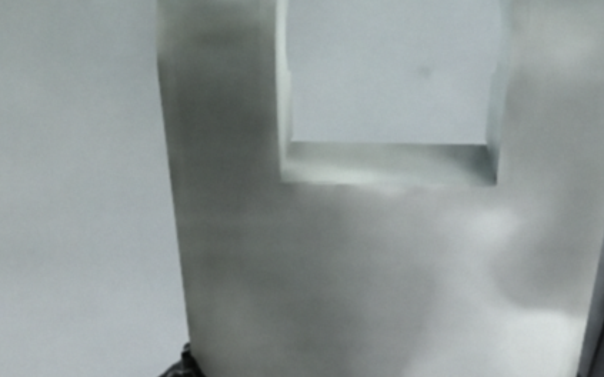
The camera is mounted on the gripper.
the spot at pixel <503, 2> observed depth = 6.7 cm
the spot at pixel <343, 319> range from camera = 7.9 cm
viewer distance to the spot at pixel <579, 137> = 6.6 cm
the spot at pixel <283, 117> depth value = 7.2 cm
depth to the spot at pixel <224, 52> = 6.5 cm
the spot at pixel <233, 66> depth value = 6.6 cm
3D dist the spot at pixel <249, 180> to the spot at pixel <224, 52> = 1.3 cm
